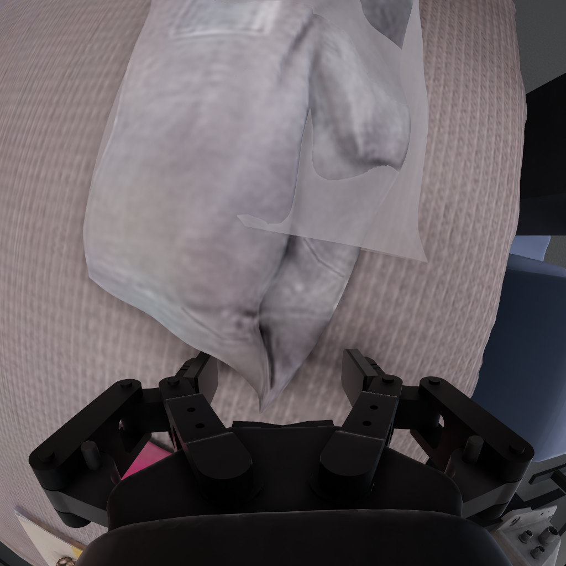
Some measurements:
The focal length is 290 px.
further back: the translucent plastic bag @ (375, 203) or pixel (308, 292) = pixel (308, 292)
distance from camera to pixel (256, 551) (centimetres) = 2
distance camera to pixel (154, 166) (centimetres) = 10
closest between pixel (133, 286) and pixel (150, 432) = pixel (150, 432)
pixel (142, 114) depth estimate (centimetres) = 11
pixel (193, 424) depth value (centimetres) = 7
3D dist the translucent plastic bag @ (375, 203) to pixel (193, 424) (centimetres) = 11
